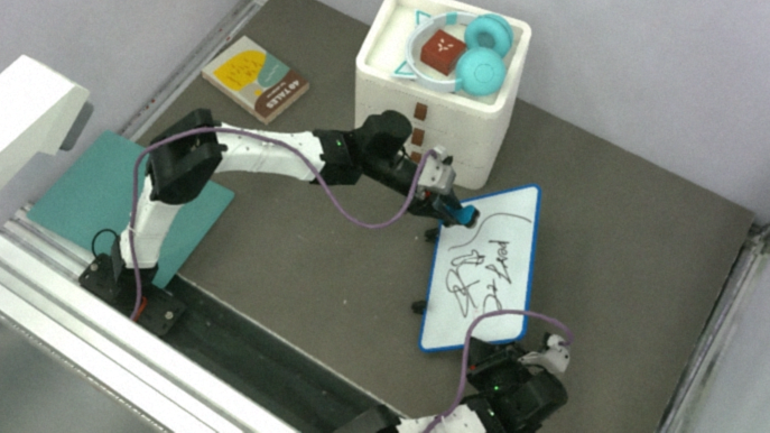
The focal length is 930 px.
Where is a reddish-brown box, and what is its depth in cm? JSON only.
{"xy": [444, 62], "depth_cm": 161.9}
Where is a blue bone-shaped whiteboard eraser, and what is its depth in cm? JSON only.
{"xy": [464, 214], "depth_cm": 155.1}
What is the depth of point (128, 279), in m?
1.528
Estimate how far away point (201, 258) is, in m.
1.717
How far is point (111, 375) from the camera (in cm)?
54.5
